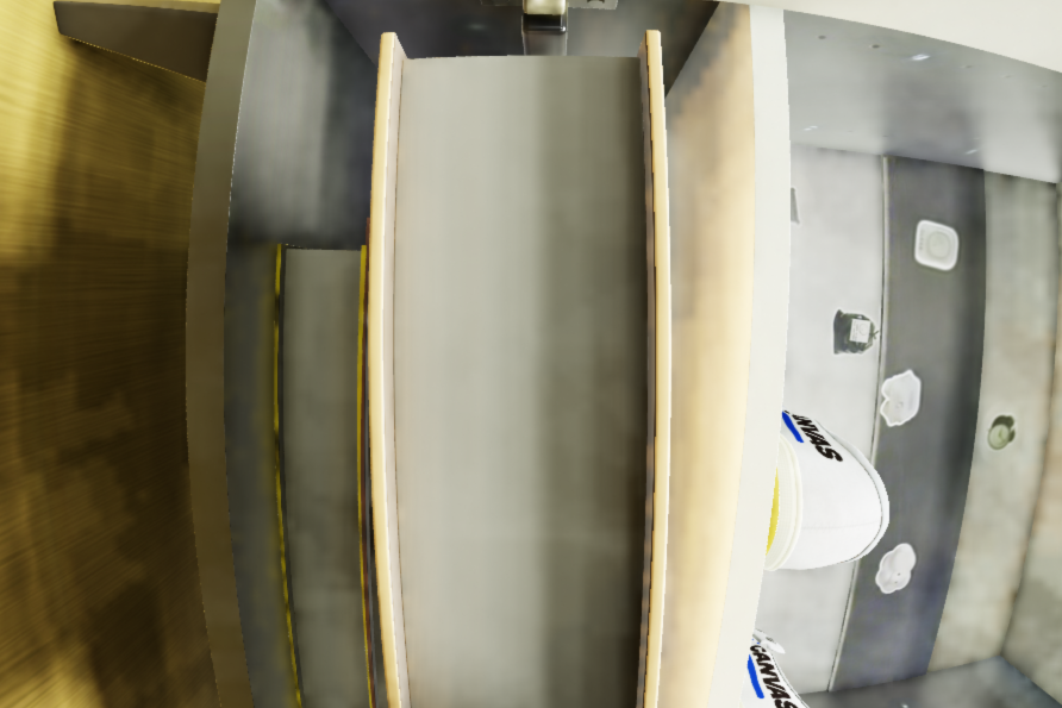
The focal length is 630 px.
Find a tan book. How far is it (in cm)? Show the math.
Position in the image: (483, 490)
Endpoints: (370, 450), (670, 447)
Size in pixels = sqrt((670 - 370)^2 + (450 - 447)^2) = 300 px
True size ≈ 3.8 cm
Distance from the camera = focal length * true size / size in pixels = 630 * 3.8 / 300 = 8.0 cm
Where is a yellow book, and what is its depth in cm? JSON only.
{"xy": [343, 685], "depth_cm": 24.9}
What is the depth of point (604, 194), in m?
0.083
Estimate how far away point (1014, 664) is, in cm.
45.8
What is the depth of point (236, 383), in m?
0.212
